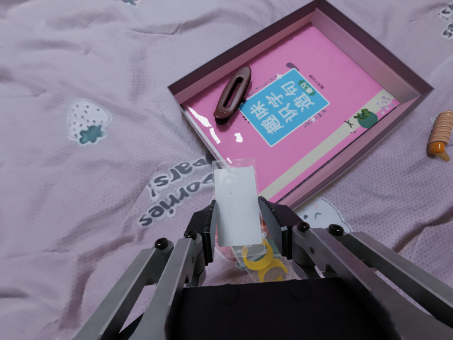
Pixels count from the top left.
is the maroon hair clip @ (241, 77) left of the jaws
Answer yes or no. no
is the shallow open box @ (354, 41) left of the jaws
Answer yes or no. no
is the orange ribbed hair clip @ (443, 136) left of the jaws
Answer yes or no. no
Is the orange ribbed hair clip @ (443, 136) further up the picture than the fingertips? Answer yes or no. yes
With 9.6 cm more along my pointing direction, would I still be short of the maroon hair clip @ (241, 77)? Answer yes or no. yes
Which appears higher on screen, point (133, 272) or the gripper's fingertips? the gripper's fingertips
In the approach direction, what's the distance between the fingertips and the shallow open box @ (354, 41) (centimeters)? 14.3
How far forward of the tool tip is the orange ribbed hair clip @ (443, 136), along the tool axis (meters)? 0.080
